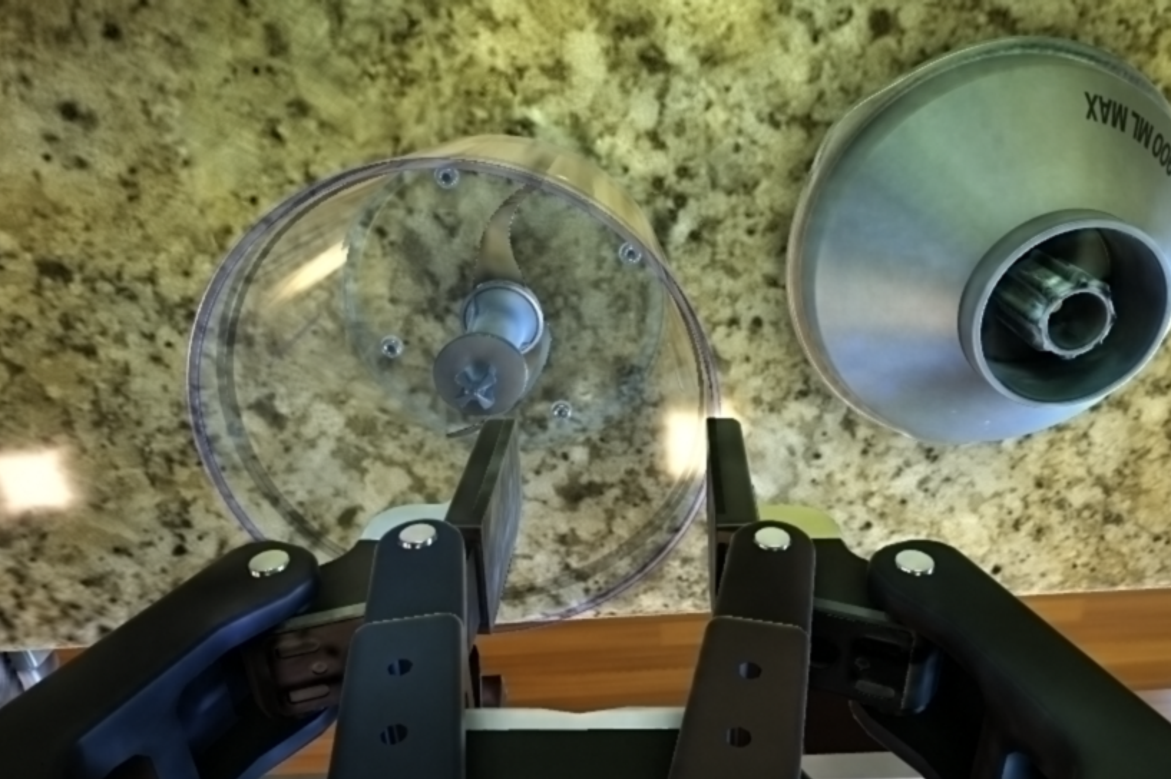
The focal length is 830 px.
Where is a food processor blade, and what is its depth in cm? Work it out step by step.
Position in the image: (496, 320)
Edges: (463, 301), (550, 334)
Size in pixels = √((550 - 463)² + (334 - 301)²) = 93 px
Real size ≈ 3.2 cm
Distance from the camera = focal length · real size / size in pixels = 830 · 3.2 / 93 = 28.6 cm
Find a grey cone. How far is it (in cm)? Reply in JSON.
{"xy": [975, 298], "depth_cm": 22.6}
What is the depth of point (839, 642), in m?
0.111
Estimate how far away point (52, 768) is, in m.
0.081
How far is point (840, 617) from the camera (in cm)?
11.0
